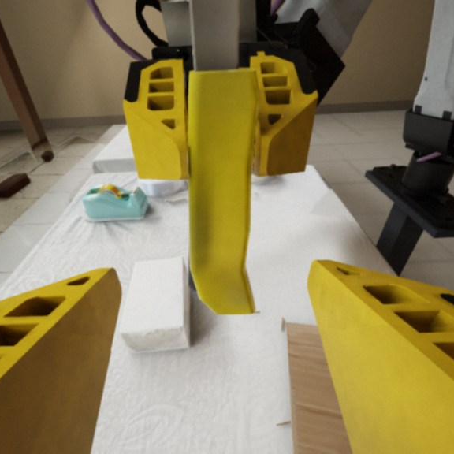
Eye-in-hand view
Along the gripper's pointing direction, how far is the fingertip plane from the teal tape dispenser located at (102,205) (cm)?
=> 32.6
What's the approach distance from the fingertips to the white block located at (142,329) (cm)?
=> 7.8
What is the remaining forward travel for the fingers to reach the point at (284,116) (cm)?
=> 3.6
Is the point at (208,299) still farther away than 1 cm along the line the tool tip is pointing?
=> Yes
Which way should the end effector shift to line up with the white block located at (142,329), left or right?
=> left
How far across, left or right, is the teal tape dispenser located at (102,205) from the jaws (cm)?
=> 18.3 to the left
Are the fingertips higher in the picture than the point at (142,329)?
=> Yes
